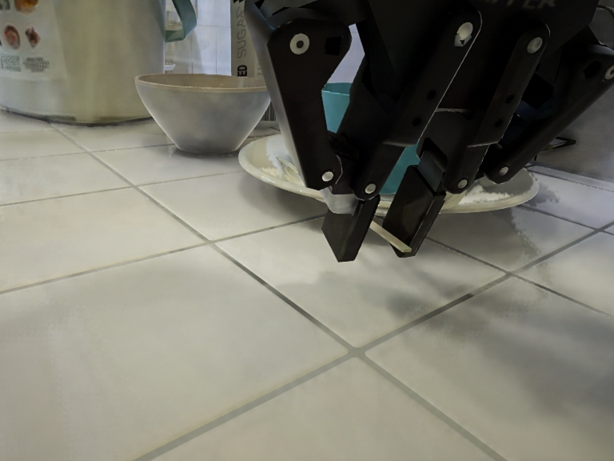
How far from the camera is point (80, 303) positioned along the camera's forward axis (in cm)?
18.3

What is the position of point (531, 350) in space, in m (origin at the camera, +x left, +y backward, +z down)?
(-0.085, -0.175, 0.045)

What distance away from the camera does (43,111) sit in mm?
504

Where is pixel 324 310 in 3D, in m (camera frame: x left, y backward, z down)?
(-0.007, -0.191, 0.033)

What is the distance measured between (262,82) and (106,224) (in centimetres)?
25.6

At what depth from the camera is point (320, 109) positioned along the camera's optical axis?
0.438 feet

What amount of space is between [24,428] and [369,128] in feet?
0.448

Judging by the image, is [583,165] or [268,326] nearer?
[268,326]

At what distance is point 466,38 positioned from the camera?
0.419ft

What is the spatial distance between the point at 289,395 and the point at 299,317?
0.145ft

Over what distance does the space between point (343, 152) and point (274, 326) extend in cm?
7.2

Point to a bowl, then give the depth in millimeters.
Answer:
(240,102), 385 millimeters

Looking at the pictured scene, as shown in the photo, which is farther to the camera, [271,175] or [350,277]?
[271,175]

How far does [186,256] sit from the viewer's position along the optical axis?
0.228m

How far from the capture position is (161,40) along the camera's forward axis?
0.543m

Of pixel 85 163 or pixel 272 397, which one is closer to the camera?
pixel 272 397

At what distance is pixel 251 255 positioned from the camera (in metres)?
0.233

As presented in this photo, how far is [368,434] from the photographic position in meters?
0.132
